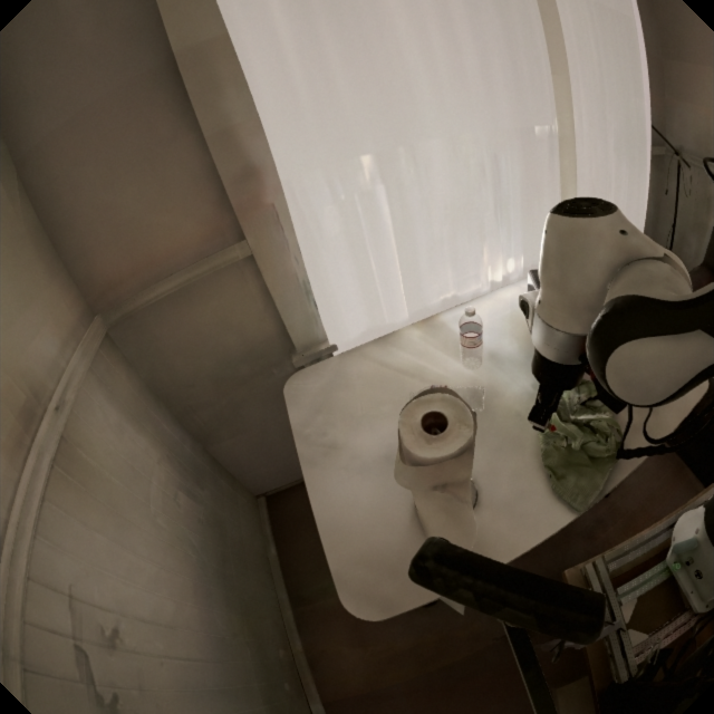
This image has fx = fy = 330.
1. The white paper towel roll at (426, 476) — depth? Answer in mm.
461
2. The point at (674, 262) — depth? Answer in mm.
197
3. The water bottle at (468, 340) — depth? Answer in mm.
830
